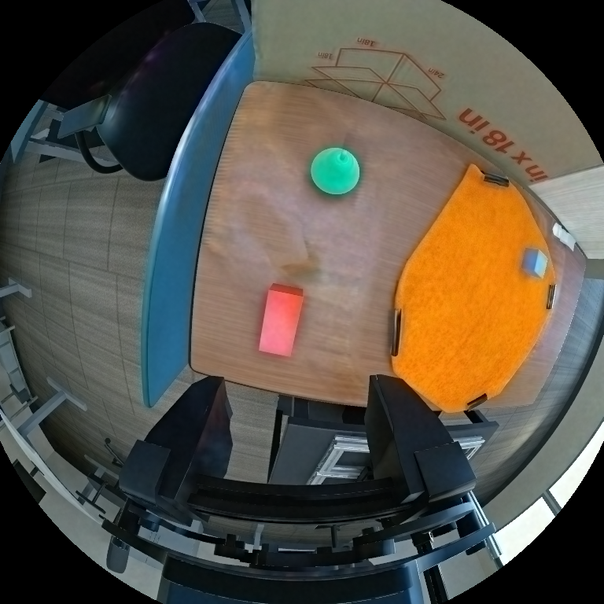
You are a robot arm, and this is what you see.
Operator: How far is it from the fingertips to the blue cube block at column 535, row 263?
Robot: Approx. 12.7 in.
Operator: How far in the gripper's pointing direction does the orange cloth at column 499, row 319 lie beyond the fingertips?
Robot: Approx. 5.3 in.
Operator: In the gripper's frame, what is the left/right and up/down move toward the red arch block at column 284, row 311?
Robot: Left by 0.5 in; down by 0.8 in.
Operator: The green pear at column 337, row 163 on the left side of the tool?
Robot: No.
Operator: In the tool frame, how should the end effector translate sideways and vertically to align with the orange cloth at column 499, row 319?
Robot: Right by 10.4 in; down by 1.9 in.
